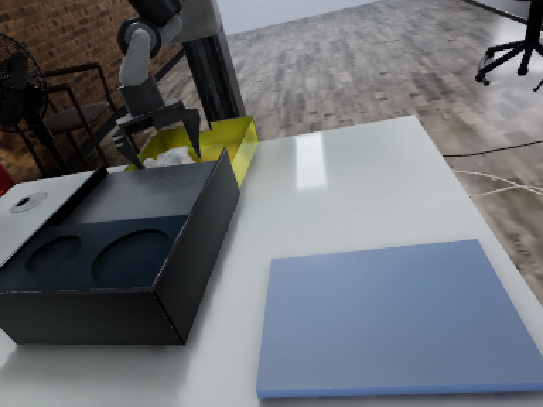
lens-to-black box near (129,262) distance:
36.1 cm
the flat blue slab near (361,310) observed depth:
33.1 cm
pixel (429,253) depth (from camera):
36.8 cm
